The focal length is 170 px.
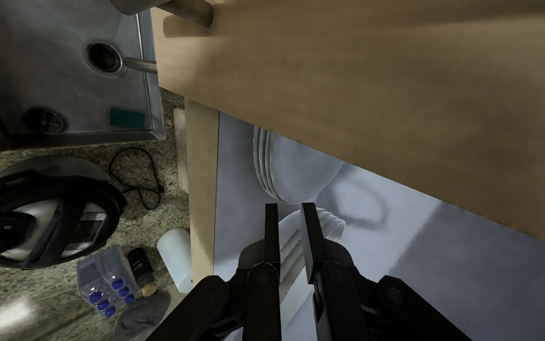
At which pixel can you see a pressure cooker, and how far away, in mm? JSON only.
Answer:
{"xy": [31, 238], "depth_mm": 381}

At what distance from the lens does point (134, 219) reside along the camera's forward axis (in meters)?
0.764

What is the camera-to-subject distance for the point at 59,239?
0.376 meters

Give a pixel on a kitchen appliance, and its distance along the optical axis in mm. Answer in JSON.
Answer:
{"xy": [22, 172], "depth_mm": 370}

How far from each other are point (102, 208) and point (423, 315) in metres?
0.638

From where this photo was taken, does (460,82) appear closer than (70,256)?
Yes

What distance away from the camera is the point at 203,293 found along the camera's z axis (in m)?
0.062

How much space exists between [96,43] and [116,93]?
0.522 feet

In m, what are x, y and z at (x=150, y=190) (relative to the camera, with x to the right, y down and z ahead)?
(-0.532, 0.085, 0.748)

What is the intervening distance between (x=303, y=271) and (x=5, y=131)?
95.6cm

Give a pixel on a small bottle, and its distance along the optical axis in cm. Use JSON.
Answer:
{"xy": [142, 274], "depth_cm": 72.7}

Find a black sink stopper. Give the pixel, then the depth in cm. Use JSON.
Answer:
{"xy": [42, 123], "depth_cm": 55.7}

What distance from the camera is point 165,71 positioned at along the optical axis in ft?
0.454

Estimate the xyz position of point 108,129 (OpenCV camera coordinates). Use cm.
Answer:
(-66.2, -16.5, 69.3)

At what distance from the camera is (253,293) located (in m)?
0.062

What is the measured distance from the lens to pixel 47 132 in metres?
0.574

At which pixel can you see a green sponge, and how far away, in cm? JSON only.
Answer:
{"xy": [128, 117], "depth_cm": 70.9}

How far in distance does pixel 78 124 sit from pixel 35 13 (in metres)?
0.313

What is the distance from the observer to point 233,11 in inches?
2.94

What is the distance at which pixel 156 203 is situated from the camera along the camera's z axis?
80.6cm

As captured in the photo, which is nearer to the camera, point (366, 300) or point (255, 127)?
point (366, 300)

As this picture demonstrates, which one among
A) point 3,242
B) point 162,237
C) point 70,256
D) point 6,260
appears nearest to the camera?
point 3,242
